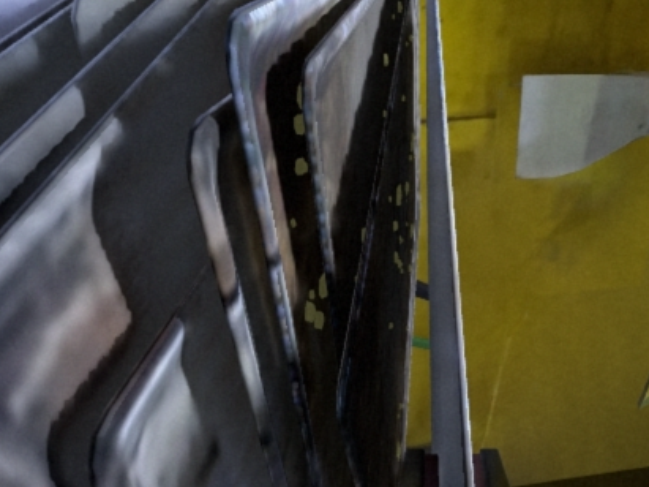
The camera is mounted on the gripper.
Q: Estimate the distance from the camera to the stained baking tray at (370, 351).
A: about 209 millimetres
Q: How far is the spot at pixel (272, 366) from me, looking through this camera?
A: about 143 millimetres
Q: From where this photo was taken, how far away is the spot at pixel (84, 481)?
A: about 99 millimetres
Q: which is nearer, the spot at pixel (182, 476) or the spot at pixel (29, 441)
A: the spot at pixel (29, 441)
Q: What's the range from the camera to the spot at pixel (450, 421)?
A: about 99 millimetres
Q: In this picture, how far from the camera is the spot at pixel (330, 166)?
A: about 152 millimetres
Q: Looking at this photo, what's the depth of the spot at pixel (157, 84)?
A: about 111 millimetres
